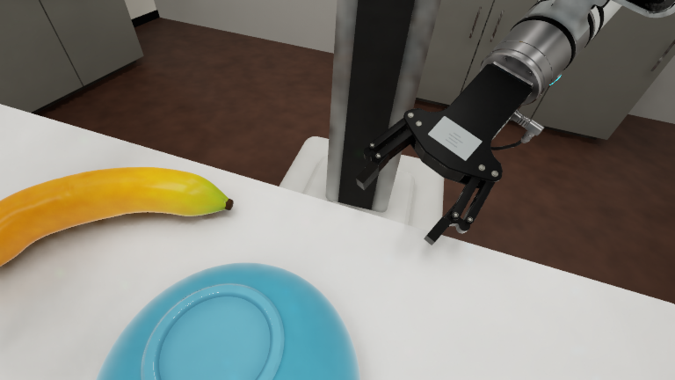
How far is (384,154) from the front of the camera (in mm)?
265

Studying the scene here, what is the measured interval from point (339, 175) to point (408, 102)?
0.255 metres

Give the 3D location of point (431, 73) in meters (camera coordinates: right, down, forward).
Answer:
(0.518, -0.645, 1.803)

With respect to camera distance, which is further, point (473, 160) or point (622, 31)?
point (622, 31)

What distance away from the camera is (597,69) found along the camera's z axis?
1.541 meters

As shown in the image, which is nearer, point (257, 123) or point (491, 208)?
point (491, 208)

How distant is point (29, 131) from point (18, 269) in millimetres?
193

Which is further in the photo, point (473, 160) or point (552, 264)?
point (552, 264)

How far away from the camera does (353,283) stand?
0.815 feet

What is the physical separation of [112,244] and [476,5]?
1.773 metres

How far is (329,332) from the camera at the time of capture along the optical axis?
174 mm

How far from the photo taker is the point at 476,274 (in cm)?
26.1

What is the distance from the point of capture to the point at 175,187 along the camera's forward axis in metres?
0.257

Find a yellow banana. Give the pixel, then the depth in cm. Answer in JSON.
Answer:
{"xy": [146, 193], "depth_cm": 25.3}

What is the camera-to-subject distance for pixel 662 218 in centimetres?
140.1

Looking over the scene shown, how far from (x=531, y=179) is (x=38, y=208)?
1.713m

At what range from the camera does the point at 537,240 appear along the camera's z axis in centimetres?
126.6

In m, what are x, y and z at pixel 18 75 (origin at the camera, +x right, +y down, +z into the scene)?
(-1.439, -0.518, 1.470)
